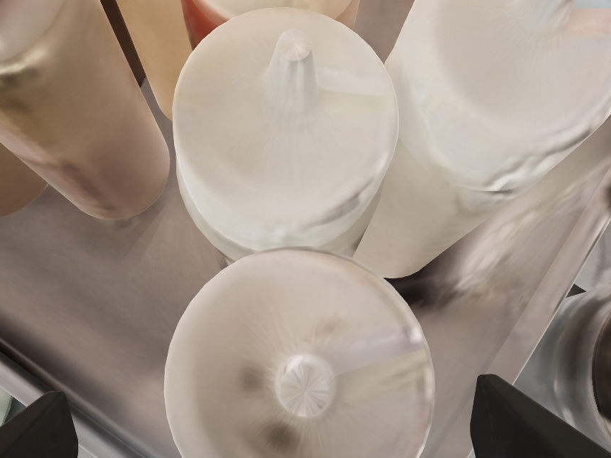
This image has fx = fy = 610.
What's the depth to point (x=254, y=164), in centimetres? 11.4
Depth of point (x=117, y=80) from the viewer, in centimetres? 18.5
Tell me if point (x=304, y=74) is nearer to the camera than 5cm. no
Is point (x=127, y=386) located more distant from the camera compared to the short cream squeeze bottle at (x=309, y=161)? yes
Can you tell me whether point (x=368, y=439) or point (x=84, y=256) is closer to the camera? point (x=368, y=439)
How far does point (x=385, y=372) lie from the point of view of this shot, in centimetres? 10.2
